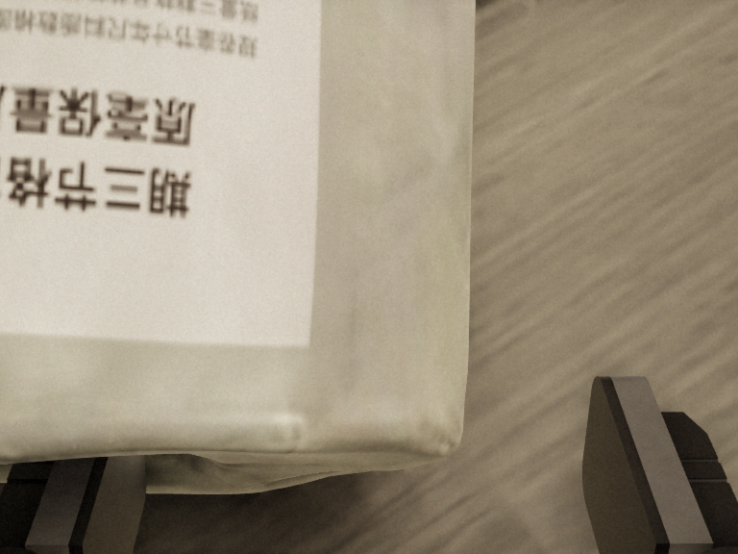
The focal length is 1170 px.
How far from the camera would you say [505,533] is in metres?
0.202

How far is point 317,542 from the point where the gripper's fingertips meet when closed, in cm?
3.8

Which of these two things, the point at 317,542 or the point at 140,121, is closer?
the point at 140,121

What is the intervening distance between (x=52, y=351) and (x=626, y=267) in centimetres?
14.3

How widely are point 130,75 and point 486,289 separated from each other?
0.123m

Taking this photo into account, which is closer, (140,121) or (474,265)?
(140,121)

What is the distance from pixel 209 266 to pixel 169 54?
0.021 meters

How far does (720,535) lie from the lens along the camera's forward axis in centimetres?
14.3

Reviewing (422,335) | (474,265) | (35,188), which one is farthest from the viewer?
(474,265)

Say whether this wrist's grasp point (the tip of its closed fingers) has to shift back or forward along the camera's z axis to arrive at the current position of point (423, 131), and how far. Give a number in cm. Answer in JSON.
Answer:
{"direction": "back", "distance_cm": 3.5}

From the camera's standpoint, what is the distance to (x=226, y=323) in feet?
0.376

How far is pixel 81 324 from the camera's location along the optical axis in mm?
110

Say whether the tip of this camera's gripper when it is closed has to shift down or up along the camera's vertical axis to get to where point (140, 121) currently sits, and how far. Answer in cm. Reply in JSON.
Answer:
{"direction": "up", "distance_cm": 3.7}

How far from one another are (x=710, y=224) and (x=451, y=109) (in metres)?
0.105

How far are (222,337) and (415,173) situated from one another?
1.33 inches

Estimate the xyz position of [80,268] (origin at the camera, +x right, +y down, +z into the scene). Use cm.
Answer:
(-2.7, -0.1, 11.0)

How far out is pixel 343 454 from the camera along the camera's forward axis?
5.11 inches

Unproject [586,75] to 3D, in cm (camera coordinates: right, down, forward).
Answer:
(4.6, -4.3, 25.0)

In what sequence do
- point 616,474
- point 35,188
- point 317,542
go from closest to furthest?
point 35,188 < point 616,474 < point 317,542

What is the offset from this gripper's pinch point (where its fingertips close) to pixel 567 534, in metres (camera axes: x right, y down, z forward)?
(0.035, 0.022, 0.030)

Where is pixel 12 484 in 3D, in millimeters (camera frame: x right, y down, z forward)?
(-46, 27, 150)

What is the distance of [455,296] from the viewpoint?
0.145 meters

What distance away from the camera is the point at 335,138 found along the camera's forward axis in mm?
123

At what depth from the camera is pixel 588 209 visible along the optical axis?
0.234 meters

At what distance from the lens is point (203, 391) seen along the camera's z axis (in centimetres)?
11.3

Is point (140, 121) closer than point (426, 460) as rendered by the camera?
Yes
